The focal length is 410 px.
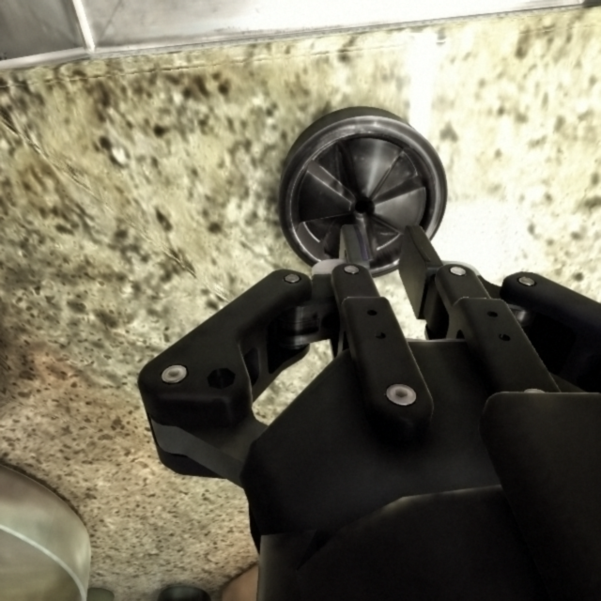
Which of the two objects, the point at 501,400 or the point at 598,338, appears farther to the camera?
the point at 598,338

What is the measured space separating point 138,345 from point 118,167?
0.13 m

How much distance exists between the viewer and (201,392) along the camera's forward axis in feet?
0.27

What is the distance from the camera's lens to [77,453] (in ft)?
1.18

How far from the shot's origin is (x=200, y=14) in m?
0.31

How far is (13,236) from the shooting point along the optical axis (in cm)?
24.6

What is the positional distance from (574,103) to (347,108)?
11.4cm

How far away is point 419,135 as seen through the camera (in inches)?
7.31

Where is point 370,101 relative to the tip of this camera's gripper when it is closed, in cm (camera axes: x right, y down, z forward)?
(0.3, -7.7, 3.6)

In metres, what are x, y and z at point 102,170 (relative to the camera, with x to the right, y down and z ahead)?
(-0.109, -0.072, 0.224)

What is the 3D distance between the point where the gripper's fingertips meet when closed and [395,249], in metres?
0.06

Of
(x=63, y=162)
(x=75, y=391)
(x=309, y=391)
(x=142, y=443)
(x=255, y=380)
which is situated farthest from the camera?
(x=142, y=443)

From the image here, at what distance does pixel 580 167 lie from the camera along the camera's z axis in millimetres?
222

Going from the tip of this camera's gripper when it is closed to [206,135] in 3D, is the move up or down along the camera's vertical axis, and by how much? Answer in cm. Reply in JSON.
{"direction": "up", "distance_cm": 6.4}

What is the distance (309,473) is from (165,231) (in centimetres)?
20.6

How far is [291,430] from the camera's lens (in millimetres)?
77

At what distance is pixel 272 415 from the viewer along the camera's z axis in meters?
0.33

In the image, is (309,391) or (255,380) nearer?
(309,391)

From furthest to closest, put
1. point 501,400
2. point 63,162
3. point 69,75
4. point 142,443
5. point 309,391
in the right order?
point 142,443
point 63,162
point 69,75
point 309,391
point 501,400

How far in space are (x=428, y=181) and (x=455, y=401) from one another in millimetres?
144

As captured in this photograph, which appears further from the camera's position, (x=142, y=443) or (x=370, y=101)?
(x=142, y=443)

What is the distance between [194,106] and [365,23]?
187mm

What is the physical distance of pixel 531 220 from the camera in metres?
0.24

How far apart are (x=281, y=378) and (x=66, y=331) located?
156 mm

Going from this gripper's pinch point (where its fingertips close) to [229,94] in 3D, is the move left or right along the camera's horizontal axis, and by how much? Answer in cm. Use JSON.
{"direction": "left", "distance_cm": 6.7}

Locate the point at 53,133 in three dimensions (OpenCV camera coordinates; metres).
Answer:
(-0.129, -0.087, 0.214)

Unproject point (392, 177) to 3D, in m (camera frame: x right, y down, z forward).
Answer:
(0.046, -0.061, 0.203)
